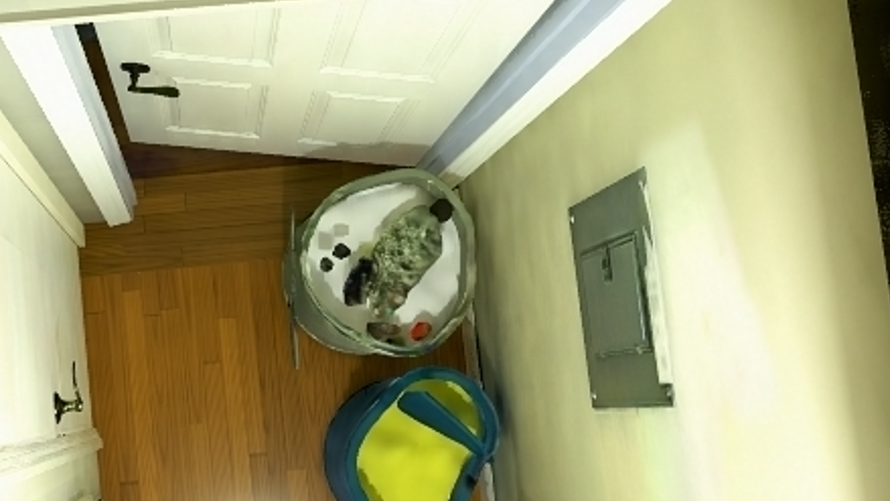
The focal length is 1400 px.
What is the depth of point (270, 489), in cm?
384.2
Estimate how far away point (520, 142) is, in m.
3.087
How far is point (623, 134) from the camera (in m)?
2.356
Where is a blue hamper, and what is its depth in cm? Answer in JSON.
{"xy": [392, 481], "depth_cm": 354.6}
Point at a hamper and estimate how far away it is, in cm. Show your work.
Position in the image: (374, 291)
Opposite edges: (370, 176), (388, 354)
Size in pixels = √((388 − 370)² + (354 − 176)²) = 179 px
Actual size ≈ 44.2 cm
Depth = focal length × actual size / size in pixels = 1400 × 44.2 / 179 = 345.7 cm
